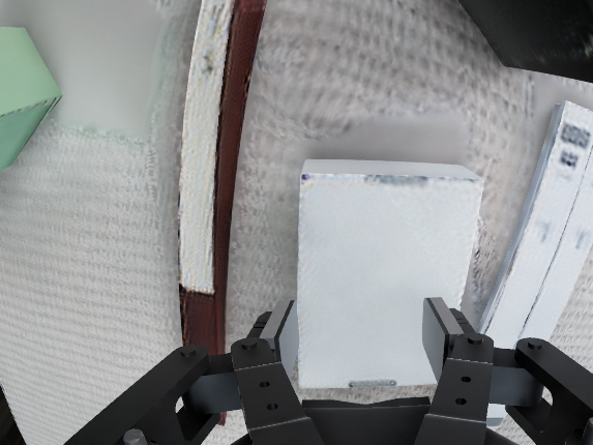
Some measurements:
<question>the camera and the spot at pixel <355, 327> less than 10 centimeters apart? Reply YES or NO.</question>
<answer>NO</answer>
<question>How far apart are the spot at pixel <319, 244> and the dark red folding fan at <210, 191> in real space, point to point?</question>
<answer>6.7 centimeters</answer>
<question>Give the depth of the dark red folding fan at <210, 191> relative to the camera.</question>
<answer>20.7 centimeters</answer>
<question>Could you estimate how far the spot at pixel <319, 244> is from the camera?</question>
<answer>19.0 centimeters</answer>
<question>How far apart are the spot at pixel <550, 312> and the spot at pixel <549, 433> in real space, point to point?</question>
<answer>18.5 centimeters</answer>
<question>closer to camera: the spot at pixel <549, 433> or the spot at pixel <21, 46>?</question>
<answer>the spot at pixel <549, 433></answer>
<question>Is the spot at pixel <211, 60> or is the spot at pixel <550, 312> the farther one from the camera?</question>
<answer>the spot at pixel <550, 312></answer>
